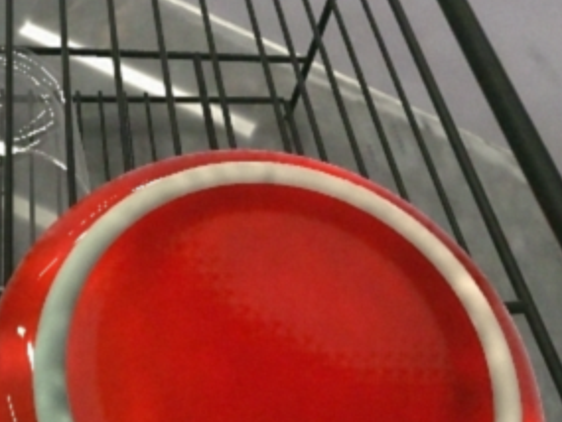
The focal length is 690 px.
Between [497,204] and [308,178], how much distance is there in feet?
1.196

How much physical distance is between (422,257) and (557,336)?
32.6cm

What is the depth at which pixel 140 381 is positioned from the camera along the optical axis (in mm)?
89

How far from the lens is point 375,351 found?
100mm

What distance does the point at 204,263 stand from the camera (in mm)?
102

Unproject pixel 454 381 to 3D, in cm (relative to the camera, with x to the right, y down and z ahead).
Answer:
(2.5, 2.5, 10.0)

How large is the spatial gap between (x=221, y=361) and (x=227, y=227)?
22 millimetres

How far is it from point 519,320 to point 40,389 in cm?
36.2

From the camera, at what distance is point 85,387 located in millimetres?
86

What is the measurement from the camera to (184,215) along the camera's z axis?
0.345ft

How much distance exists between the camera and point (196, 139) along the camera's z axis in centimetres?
42.0

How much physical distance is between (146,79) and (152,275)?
0.360 metres

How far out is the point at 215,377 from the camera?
9.2 cm

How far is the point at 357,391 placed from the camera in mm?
96

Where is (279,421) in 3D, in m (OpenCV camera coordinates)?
(0.000, 0.028, 0.090)

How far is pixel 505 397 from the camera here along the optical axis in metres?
0.098

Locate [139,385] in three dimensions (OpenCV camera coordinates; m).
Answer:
(-0.019, 0.023, 0.088)
